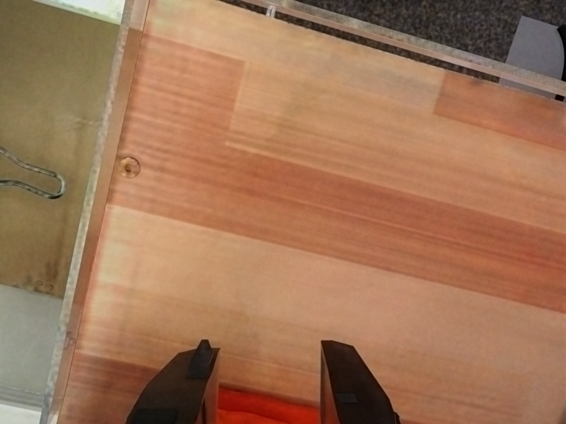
Prompt: is the point at (334, 269) closer than 4 inches to the camera
Response: nope

Prompt: What's the depth of the point at (322, 69) in this frame?
Response: 8.2 inches

Prompt: What's nearer the camera in this picture, the point at (487, 55) or the point at (555, 147)?
Response: the point at (555, 147)

